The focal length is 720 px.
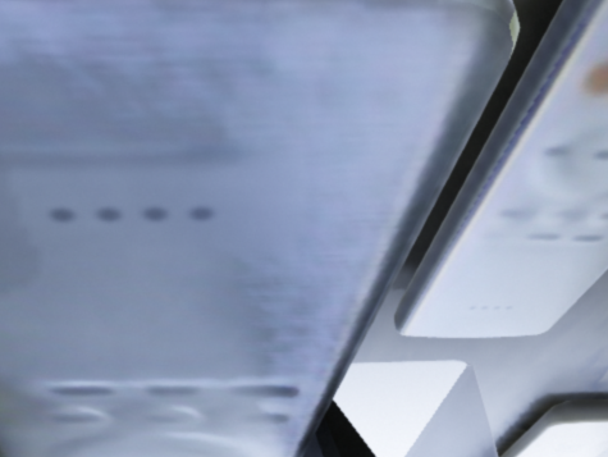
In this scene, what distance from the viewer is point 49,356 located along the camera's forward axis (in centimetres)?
7.9

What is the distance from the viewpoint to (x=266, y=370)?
0.288ft

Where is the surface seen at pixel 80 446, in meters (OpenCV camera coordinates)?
(-0.035, 0.034, 0.107)

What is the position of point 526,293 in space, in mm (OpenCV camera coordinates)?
(66, 20, 235)

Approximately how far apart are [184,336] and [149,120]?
0.034 m

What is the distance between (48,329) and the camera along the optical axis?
74mm

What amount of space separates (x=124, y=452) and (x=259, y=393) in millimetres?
32

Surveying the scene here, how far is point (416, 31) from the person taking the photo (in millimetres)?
47

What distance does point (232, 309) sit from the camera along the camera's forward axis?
2.91 inches

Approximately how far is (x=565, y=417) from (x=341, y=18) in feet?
1.127

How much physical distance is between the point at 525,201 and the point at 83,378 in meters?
0.138

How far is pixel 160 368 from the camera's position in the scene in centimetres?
8.5

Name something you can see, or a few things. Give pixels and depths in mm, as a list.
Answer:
- large white remote (118, 74): 46 mm
- small white remote (570, 448): 385 mm

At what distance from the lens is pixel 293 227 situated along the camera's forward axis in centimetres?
6.3

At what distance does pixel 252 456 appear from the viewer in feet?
0.384
